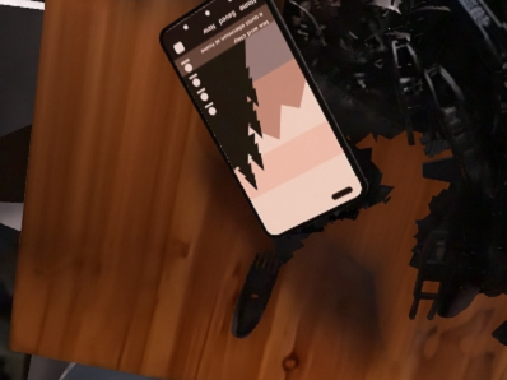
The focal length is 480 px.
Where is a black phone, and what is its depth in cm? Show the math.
Pixel: (252, 40)
Endpoints: (205, 0), (320, 219)
Apparent size = √((320 - 205)² + (219 - 0)²) = 247 px
Physical size ≈ 16.5 cm
Depth = focal length · physical size / apparent size = 480 · 16.5 / 247 = 32.1 cm
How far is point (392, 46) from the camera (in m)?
0.31
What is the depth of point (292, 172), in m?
0.33
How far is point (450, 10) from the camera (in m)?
0.30
